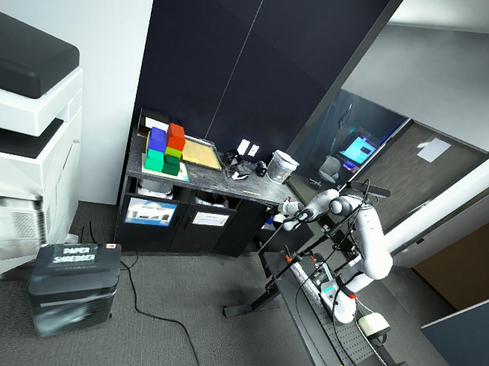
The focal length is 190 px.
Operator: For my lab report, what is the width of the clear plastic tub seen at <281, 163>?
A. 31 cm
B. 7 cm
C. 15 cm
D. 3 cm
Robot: A. 31 cm
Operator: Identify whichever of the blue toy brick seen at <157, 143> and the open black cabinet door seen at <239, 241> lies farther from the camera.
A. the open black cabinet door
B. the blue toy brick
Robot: A. the open black cabinet door
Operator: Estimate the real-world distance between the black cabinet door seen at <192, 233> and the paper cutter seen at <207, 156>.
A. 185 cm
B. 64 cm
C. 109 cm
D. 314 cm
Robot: B. 64 cm
